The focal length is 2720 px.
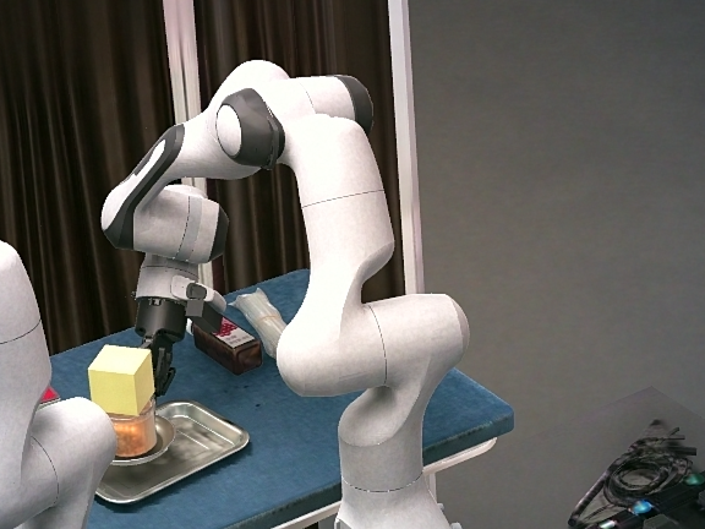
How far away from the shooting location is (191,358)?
4.24m

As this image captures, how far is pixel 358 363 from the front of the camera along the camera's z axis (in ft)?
11.50

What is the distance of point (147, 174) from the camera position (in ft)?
12.60

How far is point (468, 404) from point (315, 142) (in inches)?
26.98

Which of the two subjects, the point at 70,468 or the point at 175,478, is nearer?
the point at 70,468

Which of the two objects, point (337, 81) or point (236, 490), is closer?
point (337, 81)

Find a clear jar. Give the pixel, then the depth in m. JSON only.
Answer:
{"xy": [138, 442], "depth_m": 3.897}

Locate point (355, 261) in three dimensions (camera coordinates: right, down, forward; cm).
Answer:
(0.4, -0.4, 351.1)

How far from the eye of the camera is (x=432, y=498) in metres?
3.66

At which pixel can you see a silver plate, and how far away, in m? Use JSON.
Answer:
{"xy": [167, 435], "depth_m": 3.953}

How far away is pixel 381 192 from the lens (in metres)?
3.55

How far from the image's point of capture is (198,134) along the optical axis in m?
3.77

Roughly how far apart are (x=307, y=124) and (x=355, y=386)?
350mm

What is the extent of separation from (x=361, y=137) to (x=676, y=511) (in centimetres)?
178.6

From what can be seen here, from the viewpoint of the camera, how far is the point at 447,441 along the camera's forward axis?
3991 millimetres

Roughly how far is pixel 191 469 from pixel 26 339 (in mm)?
727

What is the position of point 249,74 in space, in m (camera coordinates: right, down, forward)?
(-0.140, -0.258, 3.688)

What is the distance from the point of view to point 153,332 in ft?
13.06

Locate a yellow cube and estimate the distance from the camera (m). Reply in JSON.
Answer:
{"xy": [121, 371], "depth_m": 3.852}

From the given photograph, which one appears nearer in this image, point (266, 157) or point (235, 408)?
point (266, 157)
